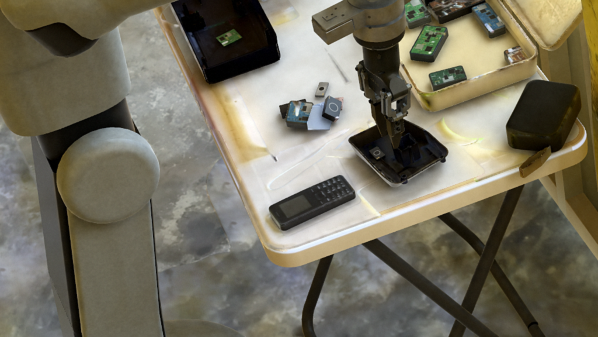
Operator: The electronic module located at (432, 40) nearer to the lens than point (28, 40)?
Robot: No
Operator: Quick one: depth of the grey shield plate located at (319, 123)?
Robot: 2.68 meters
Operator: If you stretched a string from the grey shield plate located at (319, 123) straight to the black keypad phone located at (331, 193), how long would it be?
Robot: 0.16 meters
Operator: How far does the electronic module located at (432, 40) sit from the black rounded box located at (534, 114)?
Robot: 0.27 meters
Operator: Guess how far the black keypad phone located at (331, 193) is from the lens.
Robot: 2.56 meters
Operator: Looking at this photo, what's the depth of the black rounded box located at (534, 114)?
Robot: 2.57 meters
